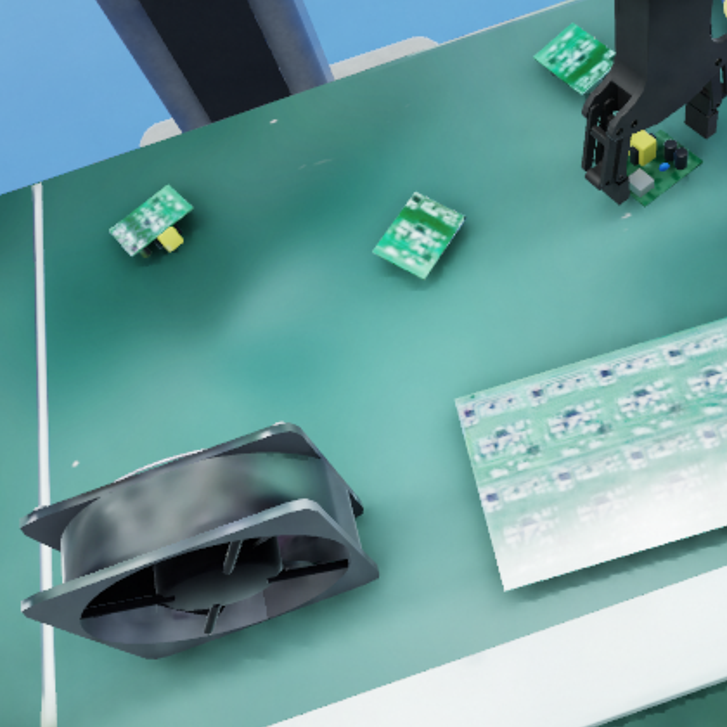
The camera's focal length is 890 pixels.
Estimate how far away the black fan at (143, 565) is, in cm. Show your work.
True span ≈ 14.1 cm
Opposite edges: (21, 610), (353, 489)
Span in the image = √((353 - 21)² + (610 - 489)²) = 353 px
Depth = focal length × true span / span in the image = 890 × 14.1 / 353 = 35.5 cm
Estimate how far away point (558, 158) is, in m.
0.560
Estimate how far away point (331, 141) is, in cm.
60.0
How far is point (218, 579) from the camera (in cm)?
37.8
